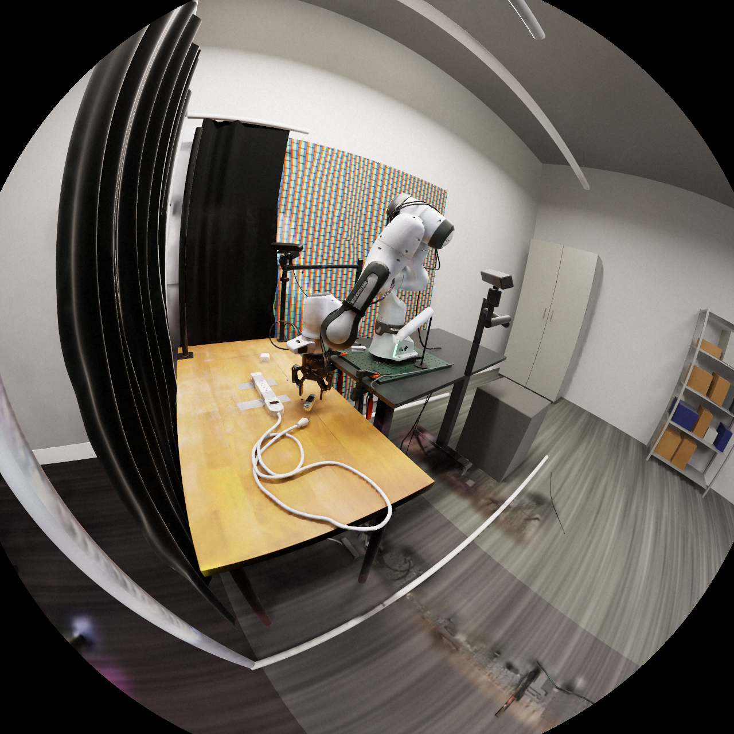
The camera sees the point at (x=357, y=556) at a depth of 1117 millimetres.
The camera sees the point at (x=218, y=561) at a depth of 385 millimetres.
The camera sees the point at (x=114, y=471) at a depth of 215 millimetres.
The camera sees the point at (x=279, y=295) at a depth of 1606 millimetres.
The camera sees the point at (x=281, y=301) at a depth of 1400 millimetres.
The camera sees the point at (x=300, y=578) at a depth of 970 millimetres.
